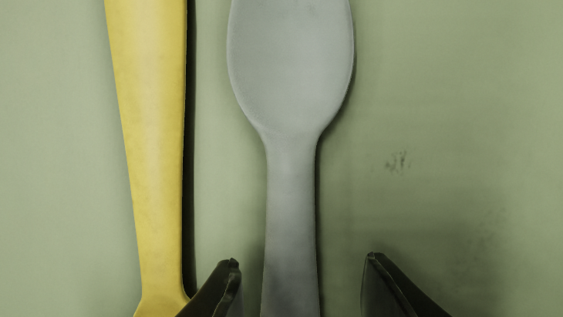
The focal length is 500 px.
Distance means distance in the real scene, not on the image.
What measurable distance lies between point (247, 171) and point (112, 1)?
56 millimetres

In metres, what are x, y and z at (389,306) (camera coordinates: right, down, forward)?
(0.021, 0.029, 0.096)

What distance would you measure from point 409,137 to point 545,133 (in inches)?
1.50

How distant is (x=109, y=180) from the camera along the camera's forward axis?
141mm

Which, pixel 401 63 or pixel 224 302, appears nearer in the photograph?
pixel 224 302

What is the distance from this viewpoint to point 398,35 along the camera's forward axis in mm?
134

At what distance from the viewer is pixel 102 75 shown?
135mm

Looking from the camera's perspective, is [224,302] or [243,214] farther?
[243,214]

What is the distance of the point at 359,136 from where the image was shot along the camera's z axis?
0.457ft

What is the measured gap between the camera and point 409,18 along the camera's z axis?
5.23 inches

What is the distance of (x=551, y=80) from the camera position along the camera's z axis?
0.449 feet

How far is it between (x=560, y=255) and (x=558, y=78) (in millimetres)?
52

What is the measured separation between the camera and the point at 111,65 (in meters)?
0.134

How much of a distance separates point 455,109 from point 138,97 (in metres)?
0.085

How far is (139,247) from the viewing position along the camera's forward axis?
13.4cm

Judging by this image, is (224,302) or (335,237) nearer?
(224,302)

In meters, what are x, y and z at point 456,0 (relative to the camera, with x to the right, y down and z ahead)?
(0.046, -0.042, 0.132)
